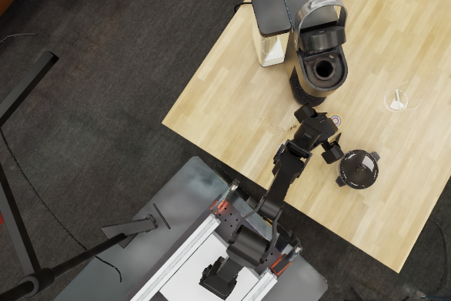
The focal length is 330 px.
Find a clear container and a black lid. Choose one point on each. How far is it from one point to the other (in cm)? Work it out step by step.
Clear container: pixel (412, 99), depth: about 109.2 cm
Black lid: pixel (352, 166), depth: about 101.6 cm
Offset in the image plane: about 30.3 cm
Depth offset = 109.2 - 101.6 = 7.6 cm
Distance = sqrt(offset in the image plane^2 + depth offset^2) = sqrt(30.3^2 + 7.6^2) = 31.2 cm
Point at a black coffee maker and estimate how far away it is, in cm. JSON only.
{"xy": [314, 48], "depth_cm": 76.4}
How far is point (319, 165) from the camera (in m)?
1.087
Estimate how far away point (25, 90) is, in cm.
64.5
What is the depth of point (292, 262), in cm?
103.4
